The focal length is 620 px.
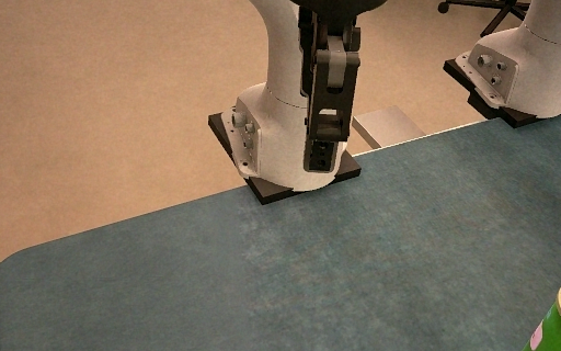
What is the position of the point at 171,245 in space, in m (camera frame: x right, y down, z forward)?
(-0.146, 0.093, 0.826)

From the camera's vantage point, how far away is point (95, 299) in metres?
0.752

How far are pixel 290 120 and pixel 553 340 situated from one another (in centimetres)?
42.4

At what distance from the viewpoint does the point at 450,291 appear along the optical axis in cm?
81.5

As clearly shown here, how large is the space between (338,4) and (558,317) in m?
0.389

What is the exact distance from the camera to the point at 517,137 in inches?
42.35

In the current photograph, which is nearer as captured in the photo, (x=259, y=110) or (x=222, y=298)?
(x=222, y=298)

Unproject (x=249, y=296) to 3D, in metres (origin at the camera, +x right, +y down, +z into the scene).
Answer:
(-0.039, 0.153, 0.777)

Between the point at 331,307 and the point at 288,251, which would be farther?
the point at 288,251

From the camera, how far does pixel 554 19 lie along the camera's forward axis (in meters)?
1.000

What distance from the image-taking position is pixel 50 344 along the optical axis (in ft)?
2.305

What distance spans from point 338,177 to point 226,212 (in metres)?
0.182

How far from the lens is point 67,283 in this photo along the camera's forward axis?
765 millimetres

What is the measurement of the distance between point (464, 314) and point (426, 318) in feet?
0.169

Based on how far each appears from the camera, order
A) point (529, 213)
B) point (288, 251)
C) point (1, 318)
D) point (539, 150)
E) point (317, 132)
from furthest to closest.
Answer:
point (539, 150), point (529, 213), point (288, 251), point (1, 318), point (317, 132)

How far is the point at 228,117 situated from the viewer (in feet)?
3.299

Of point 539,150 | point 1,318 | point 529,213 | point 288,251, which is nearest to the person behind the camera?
point 1,318

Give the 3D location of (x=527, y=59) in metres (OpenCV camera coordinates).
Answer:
(0.426, -0.199, 1.061)

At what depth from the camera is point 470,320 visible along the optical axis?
0.783m

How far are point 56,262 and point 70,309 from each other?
0.077 m

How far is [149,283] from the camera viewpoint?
2.550ft

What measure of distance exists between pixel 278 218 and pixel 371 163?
20.0 centimetres
